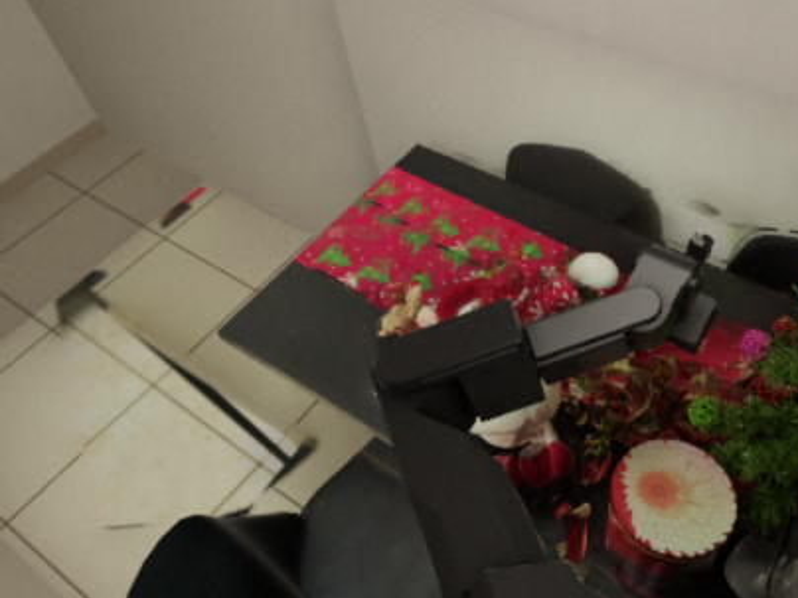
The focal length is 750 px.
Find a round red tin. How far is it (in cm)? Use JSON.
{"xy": [658, 581], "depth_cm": 100.3}
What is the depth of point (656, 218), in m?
1.49
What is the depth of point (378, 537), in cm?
145.0
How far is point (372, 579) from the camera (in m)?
1.40
